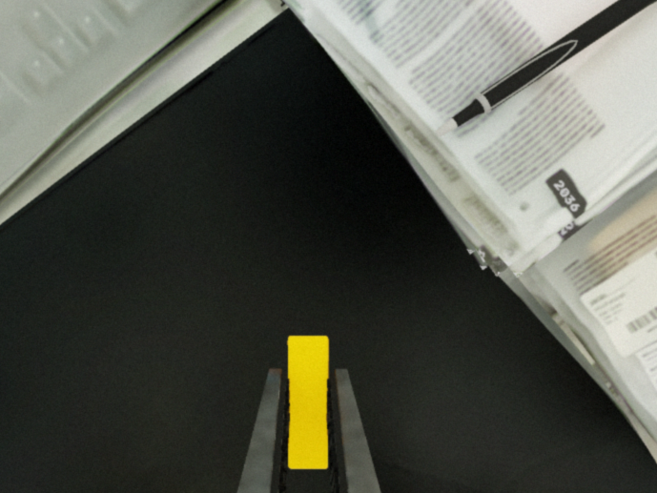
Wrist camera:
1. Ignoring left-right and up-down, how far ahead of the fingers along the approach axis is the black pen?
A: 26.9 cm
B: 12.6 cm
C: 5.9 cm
C
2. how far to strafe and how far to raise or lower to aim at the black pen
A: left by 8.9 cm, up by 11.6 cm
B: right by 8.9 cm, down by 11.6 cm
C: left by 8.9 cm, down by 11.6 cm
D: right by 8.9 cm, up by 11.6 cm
D
